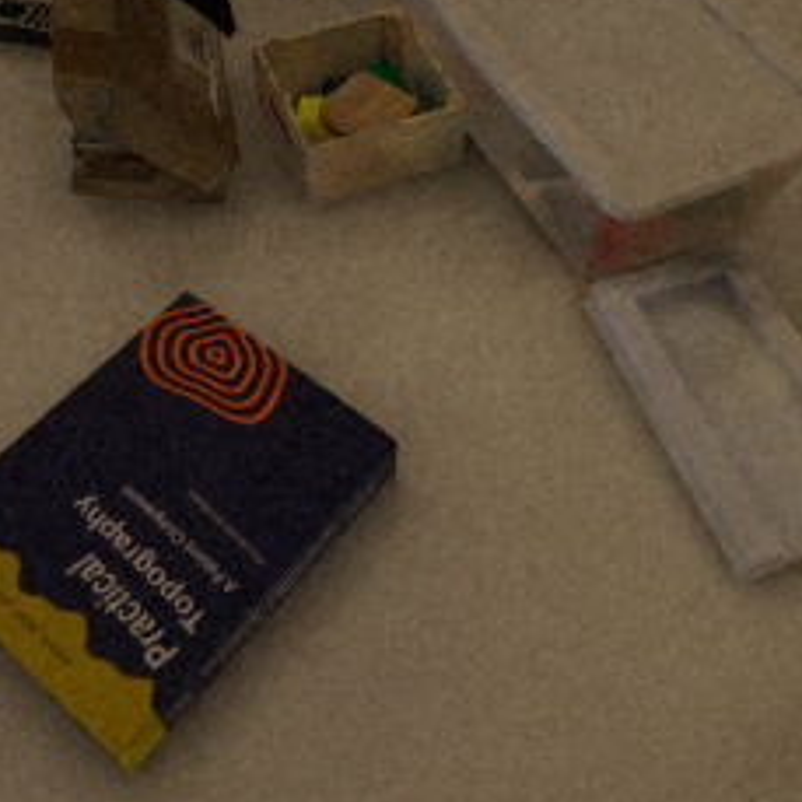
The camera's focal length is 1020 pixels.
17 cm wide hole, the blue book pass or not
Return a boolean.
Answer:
False
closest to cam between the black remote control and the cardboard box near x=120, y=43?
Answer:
The cardboard box.
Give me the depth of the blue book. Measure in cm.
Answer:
~61.3 cm.
